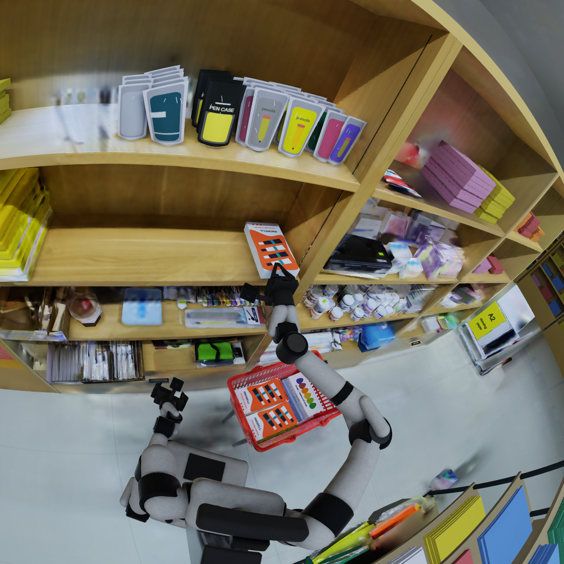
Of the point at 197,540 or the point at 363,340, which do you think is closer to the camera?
the point at 197,540

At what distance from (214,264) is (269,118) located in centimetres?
45.5

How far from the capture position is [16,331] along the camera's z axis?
2.157 feet

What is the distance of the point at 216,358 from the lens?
4.369 feet

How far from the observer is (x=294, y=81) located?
2.015 ft

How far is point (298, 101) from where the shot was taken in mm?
488

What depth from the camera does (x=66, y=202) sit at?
0.69m

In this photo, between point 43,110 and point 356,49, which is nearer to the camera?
point 43,110

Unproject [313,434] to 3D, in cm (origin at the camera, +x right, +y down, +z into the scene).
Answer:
(21.1, 103.4, 168.7)

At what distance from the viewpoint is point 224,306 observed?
114.3cm

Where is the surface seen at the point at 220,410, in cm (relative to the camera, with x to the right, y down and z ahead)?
(-38.7, 81.2, 159.5)

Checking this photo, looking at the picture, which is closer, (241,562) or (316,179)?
(241,562)

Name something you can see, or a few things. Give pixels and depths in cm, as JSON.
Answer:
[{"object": "violet pencil pack", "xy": [346, 137], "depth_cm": 58.3}, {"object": "purple white packs", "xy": [450, 255], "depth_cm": 117.6}, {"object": "red plastic basket", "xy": [230, 385], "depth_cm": 99.3}]

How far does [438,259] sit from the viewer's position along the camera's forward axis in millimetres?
1115

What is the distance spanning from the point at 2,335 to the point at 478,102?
2014 mm

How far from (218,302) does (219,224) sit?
0.34 m

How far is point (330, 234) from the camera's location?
2.418ft

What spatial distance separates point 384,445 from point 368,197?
59.4 centimetres
